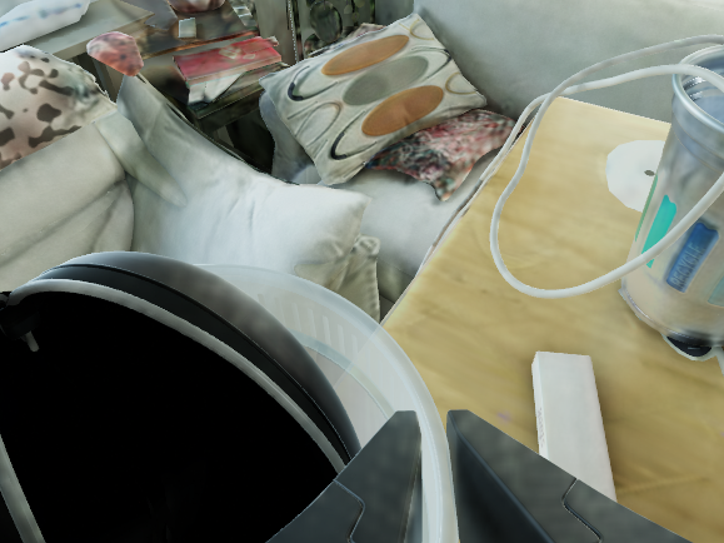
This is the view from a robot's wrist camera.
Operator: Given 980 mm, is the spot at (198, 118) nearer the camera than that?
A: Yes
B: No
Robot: B
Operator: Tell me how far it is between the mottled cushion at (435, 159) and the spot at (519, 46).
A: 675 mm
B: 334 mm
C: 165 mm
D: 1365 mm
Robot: B
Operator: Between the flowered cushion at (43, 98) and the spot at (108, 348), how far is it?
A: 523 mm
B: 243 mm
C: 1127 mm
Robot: C
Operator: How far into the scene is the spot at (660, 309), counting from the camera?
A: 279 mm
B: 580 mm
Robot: A
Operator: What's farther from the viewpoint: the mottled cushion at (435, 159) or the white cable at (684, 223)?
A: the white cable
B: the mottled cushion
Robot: B
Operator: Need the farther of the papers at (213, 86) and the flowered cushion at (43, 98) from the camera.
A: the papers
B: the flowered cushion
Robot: A
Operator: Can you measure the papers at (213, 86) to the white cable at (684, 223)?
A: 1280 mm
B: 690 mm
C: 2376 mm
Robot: A
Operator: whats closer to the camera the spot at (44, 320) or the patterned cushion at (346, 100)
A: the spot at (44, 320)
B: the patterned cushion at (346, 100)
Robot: A
